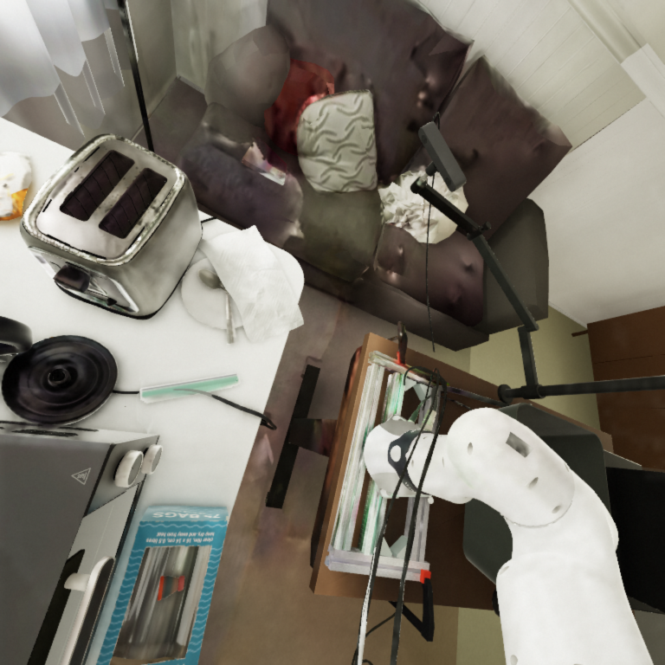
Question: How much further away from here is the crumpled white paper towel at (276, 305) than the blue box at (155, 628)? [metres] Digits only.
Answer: 0.24

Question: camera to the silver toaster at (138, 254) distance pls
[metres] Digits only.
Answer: 0.40

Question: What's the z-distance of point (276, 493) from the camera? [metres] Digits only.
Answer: 1.14

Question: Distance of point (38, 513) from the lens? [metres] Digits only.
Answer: 0.28

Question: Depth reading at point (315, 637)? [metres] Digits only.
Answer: 1.15

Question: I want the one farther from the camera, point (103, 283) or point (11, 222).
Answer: point (11, 222)

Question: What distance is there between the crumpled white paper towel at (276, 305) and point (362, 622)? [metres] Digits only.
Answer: 0.54

